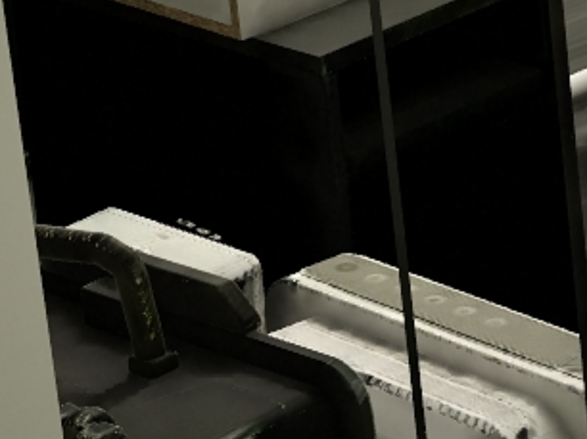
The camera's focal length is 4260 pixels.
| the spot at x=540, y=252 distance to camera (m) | 4.32 |
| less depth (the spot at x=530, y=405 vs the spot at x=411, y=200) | spot at x=530, y=405 |
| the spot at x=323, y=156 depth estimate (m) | 4.08 |
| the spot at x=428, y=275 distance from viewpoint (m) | 4.22 |
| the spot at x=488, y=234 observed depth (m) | 4.26 |
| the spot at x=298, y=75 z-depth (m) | 4.07 |
